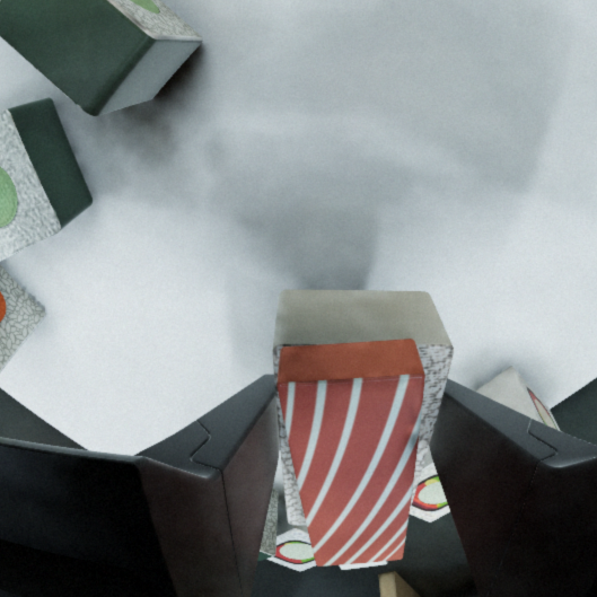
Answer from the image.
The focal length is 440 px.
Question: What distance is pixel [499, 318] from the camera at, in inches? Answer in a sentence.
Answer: It's about 5.6 in away.

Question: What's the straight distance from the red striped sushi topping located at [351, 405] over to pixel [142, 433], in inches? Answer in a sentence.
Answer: It comes to 5.4 in.

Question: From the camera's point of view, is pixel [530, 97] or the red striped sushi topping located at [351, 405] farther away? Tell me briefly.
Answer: Farther: pixel [530, 97]

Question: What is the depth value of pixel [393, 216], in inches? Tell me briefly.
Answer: 4.9 in or so.

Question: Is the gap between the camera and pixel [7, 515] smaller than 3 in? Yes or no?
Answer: yes

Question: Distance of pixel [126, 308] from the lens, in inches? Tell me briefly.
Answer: Around 5.7 in.

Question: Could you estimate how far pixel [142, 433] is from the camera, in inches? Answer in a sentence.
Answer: Pixel [142, 433] sits about 7.1 in away.

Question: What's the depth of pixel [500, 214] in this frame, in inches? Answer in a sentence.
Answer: The camera is 4.8 in from pixel [500, 214].

